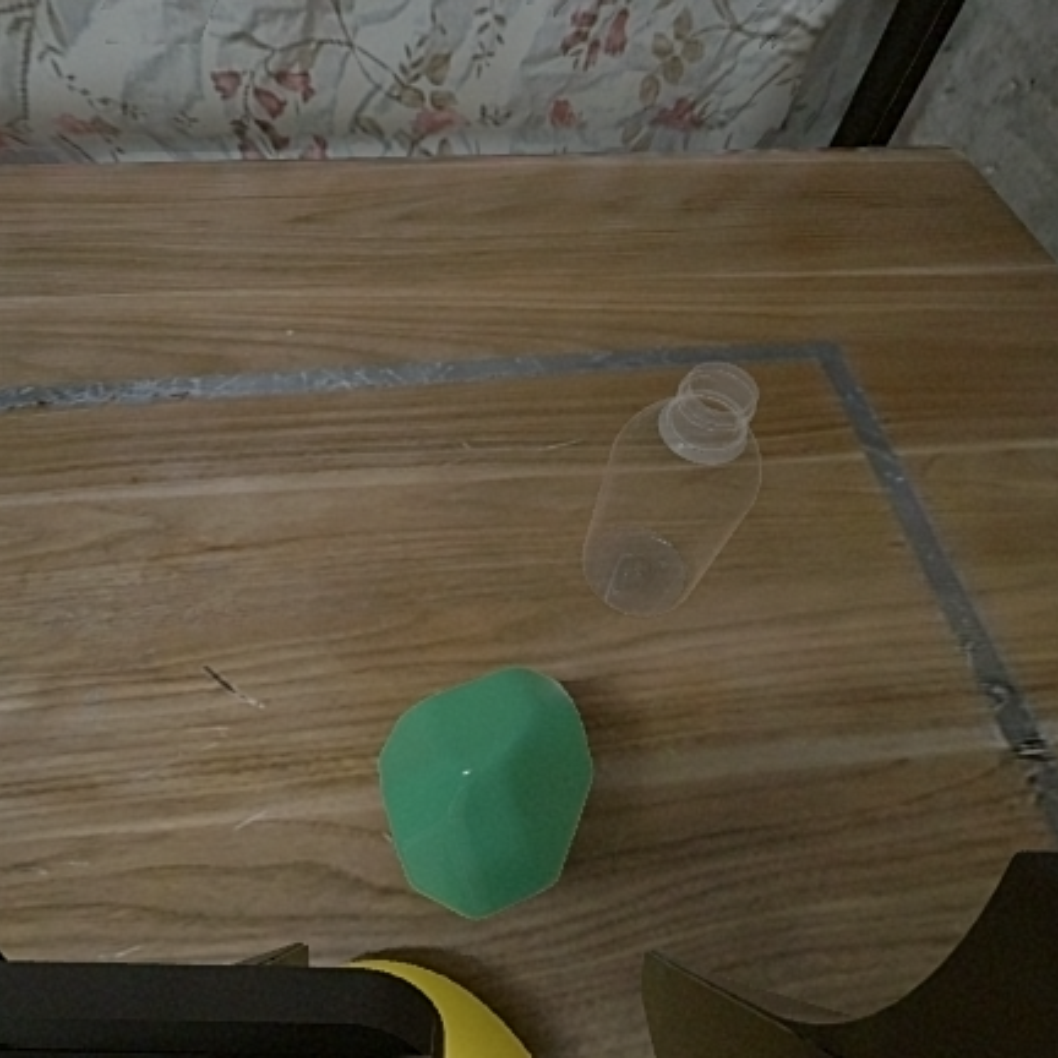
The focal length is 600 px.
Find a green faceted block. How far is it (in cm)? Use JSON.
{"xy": [461, 750], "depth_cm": 19.0}
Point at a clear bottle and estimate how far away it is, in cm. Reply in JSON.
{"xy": [633, 549], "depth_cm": 25.3}
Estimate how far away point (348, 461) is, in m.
0.355
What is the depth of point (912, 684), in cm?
29.8
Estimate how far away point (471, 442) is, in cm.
36.5
